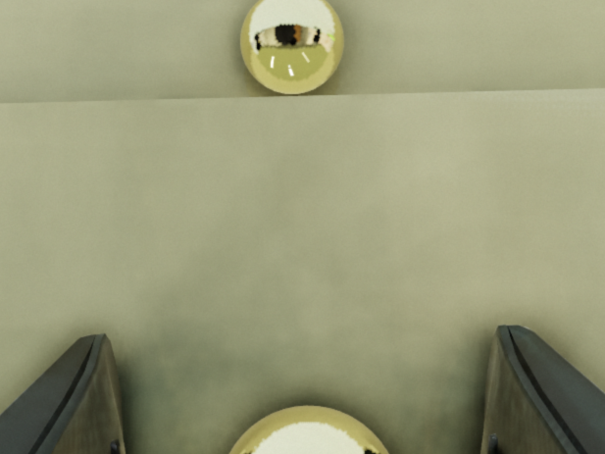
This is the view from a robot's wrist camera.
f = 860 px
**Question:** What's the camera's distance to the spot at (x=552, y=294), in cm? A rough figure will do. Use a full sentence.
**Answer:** From where the picture was taken, the spot at (x=552, y=294) is about 11 centimetres away.

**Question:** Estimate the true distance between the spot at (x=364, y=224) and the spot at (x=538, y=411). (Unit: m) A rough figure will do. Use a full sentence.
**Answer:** From the spot at (x=364, y=224) to the spot at (x=538, y=411) it is 0.04 metres.

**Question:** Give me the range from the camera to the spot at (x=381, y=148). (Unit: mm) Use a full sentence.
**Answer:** From the lens, the spot at (x=381, y=148) is about 113 millimetres away.

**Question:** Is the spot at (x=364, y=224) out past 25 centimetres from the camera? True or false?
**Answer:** false

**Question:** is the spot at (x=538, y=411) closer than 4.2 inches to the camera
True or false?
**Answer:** true

